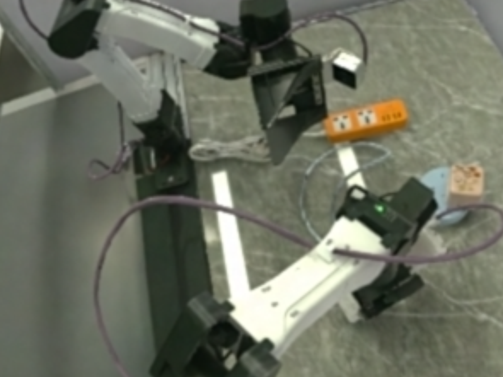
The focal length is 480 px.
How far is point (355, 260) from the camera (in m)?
0.44
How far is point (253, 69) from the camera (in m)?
0.63
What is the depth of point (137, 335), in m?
0.79
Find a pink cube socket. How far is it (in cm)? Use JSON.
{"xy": [471, 186], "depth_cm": 71.6}
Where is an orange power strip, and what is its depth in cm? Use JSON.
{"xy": [335, 133], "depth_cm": 90.1}
